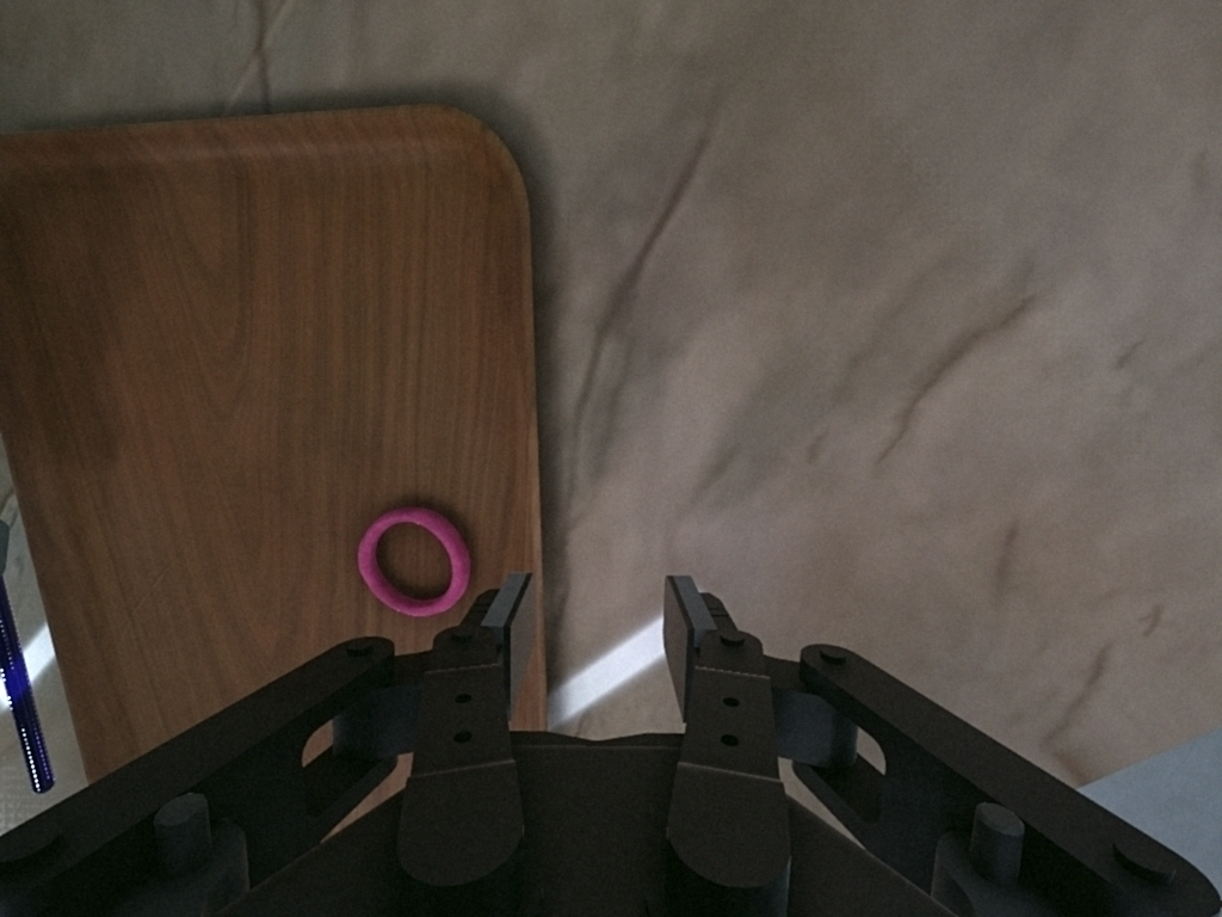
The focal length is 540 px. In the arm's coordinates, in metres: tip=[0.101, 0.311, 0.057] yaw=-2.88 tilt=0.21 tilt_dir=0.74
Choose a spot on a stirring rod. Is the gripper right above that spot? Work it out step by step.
Stirring rod: at (28, 728)
Going straight down, the gripper lands at: (622, 555)
Error right in the picture ≈ -0.207 m
Error up in the picture ≈ -0.070 m
Picture right, in the arm's axes = (cos(yaw), sin(yaw)) = (cos(-2.88), sin(-2.88)) = (-0.966, -0.259)
Picture up, in the arm's axes = (-sin(yaw), cos(yaw)) = (0.259, -0.966)
Move = error right * picture right + error up * picture up = -0.207 * (-0.966, -0.259) + (-0.070) * (0.259, -0.966) = (0.182, 0.121) m
New position = tip + move = (0.101, 0.311) + (0.182, 0.121) = (0.283, 0.432) m
Distance to move = sqrt(0.182^2 + 0.121^2) = 0.219 m
Lined up (within 0.02 m)? 0.219 >= 0.02, so no
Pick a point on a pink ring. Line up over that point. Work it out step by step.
Pink ring: at (401, 604)
Going straight down, the gripper lands at: (622, 555)
Error right in the picture ≈ -0.079 m
Error up in the picture ≈ -0.023 m
Picture right, in the arm's axes = (cos(yaw), sin(yaw)) = (cos(-2.88), sin(-2.88)) = (-0.966, -0.259)
Picture up, in the arm's axes = (-sin(yaw), cos(yaw)) = (0.259, -0.966)
Move = error right * picture right + error up * picture up = -0.079 * (-0.966, -0.259) + (-0.023) * (0.259, -0.966) = (0.070, 0.043) m
New position = tip + move = (0.101, 0.311) + (0.070, 0.043) = (0.171, 0.354) m
Distance to move = sqrt(0.070^2 + 0.043^2) = 0.082 m
Already lined up (within 0.02 m)? 0.082 >= 0.02, so no
